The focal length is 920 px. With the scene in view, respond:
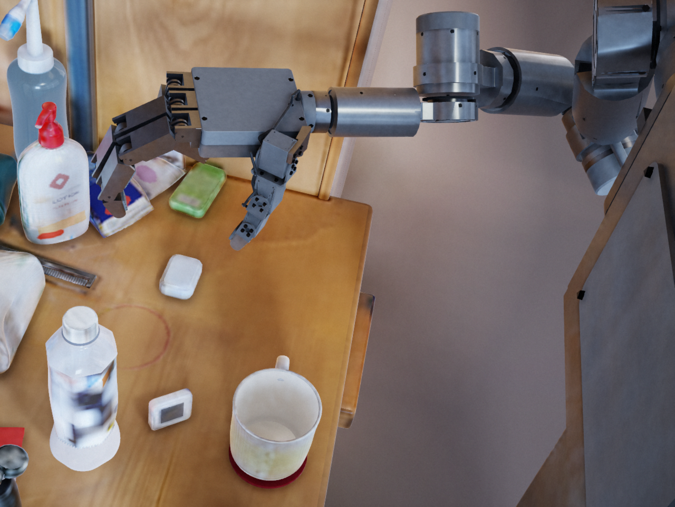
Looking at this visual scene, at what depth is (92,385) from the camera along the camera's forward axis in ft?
2.658

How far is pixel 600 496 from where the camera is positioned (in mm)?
540

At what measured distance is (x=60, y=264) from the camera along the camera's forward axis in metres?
1.083

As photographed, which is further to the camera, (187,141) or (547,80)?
(547,80)

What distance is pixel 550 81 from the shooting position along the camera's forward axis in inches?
40.25

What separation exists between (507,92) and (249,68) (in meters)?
0.278

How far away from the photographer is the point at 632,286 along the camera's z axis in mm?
572

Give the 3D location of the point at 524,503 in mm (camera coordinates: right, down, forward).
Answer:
(155, 208, 765)

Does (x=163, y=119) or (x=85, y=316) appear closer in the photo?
(x=85, y=316)

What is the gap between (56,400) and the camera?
83.1 centimetres

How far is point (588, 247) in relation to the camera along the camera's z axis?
2.301 feet

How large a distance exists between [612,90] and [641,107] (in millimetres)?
68

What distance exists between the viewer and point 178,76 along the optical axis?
2.950ft

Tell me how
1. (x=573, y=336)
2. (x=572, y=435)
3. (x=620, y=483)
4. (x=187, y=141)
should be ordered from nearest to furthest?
1. (x=620, y=483)
2. (x=572, y=435)
3. (x=573, y=336)
4. (x=187, y=141)

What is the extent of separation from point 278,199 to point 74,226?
331 mm

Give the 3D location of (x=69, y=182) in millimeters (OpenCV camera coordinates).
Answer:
(-306, -81, 1049)

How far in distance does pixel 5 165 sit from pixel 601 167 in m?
0.722
